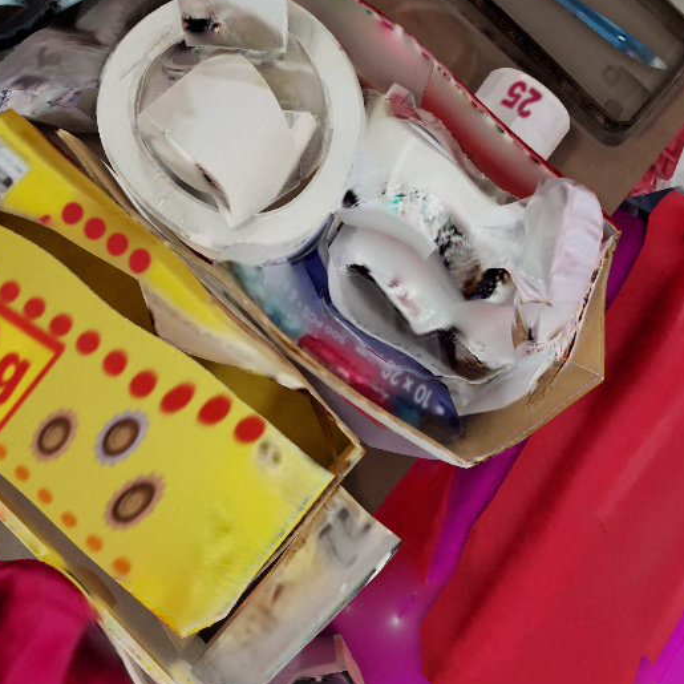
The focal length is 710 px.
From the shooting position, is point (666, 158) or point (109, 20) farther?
point (666, 158)

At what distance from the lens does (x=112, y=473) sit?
0.25 meters

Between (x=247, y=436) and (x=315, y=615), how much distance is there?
0.428 ft

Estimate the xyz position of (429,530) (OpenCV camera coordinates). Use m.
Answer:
(0.070, 0.151, 0.555)

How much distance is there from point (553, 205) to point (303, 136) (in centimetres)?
10.2

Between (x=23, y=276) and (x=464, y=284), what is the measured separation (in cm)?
16.6

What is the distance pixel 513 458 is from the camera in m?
0.56

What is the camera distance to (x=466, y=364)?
0.33 meters

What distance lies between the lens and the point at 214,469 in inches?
9.10

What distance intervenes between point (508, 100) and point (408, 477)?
12.40 inches

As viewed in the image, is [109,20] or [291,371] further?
[109,20]

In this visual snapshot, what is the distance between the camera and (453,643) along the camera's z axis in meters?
0.54

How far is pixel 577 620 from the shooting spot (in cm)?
53.8

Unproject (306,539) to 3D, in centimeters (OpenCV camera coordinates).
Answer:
(-1.6, 8.7, 30.9)

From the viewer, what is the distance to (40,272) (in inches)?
9.63

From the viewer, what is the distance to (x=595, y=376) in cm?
27.6

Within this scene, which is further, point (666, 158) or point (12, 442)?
point (666, 158)
